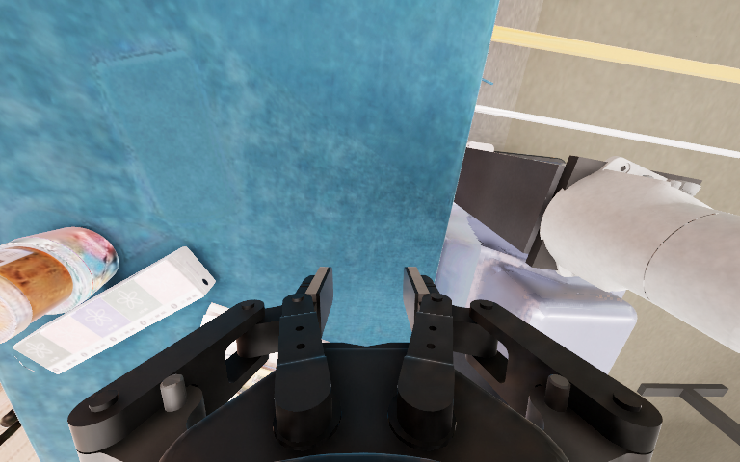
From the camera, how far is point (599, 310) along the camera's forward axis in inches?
18.20

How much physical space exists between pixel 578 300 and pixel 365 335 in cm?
37.0

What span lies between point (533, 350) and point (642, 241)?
0.310 m

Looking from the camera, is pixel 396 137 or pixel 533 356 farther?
pixel 396 137

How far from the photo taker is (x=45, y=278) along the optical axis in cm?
29.2

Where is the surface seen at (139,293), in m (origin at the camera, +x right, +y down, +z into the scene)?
(-0.300, 0.081, 0.357)

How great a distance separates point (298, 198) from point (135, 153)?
0.663ft

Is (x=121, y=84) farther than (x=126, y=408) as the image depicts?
Yes

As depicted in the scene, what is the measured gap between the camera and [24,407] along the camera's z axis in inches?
18.49

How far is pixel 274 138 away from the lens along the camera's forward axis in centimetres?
34.5

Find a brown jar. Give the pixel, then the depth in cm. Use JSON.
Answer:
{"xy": [32, 278], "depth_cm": 28.2}

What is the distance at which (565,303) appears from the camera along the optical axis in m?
0.461

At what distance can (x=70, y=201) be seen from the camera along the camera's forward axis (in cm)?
35.4

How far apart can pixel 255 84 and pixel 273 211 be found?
0.512ft

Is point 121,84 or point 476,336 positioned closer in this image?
point 476,336

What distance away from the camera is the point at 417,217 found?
15.68 inches

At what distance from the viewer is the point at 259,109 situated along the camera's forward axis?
1.089 ft

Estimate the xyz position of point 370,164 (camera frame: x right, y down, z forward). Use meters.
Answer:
(0.001, -0.089, 0.366)
